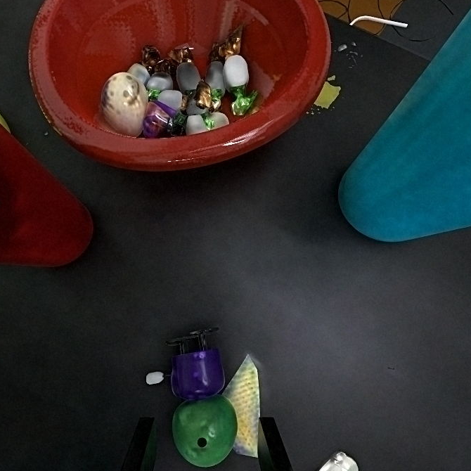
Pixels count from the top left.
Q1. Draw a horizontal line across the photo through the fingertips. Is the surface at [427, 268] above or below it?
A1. In the photo, the surface at [427, 268] is above the fingertips.

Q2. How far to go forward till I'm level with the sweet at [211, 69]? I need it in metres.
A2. Roughly 0.098 metres ahead of the tips.

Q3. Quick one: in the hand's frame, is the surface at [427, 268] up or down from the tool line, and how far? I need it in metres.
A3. Move the gripper 0.068 metres up.

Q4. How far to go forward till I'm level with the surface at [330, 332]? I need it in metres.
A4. Roughly 0.038 metres ahead of the tips.

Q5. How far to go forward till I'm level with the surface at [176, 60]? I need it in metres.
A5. Roughly 0.103 metres ahead of the tips.

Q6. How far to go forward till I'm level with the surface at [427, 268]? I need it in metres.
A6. Roughly 0.050 metres ahead of the tips.

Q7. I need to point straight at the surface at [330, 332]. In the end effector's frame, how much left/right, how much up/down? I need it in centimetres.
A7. You'd move 7.8 centimetres right and 2.9 centimetres up.

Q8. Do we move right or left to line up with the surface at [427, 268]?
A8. Right!

